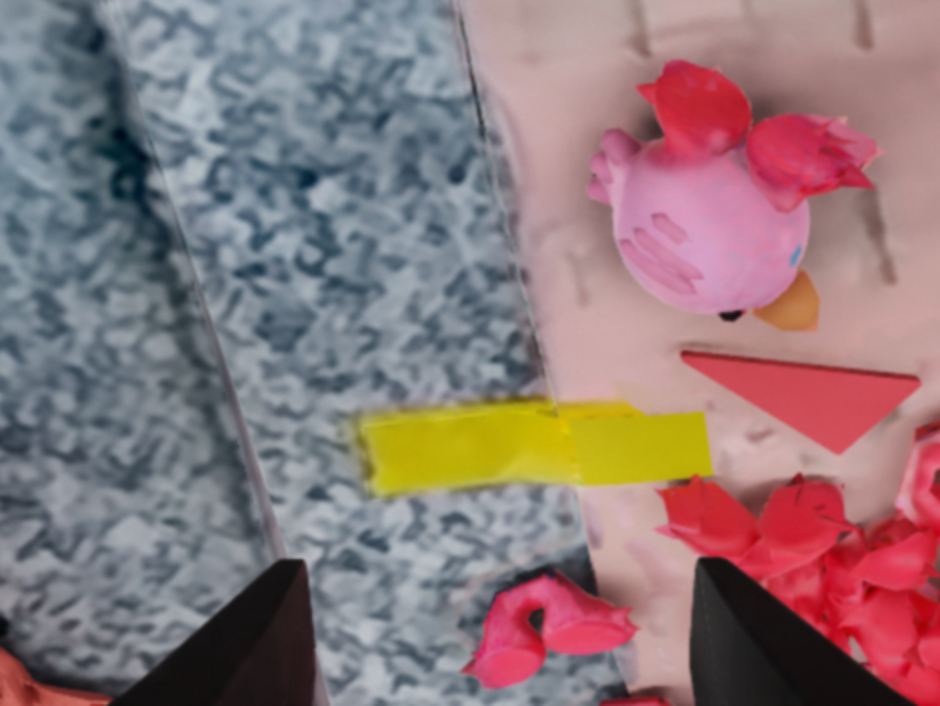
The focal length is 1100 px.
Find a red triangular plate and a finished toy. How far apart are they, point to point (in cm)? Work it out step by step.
Red triangular plate: pixel (846, 392), depth ≈ 19.2 cm
Finished toy: pixel (739, 247), depth ≈ 15.4 cm
Difference across the image ≈ 3.8 cm
Depth difference = 19.2 - 15.4 = 3.8 cm
Total distance = sqrt(difference across the image^2 + depth difference^2) = sqrt(3.8^2 + 3.8^2) = 5.4 cm
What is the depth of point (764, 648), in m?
0.086
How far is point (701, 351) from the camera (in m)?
0.192
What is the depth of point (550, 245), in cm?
18.7
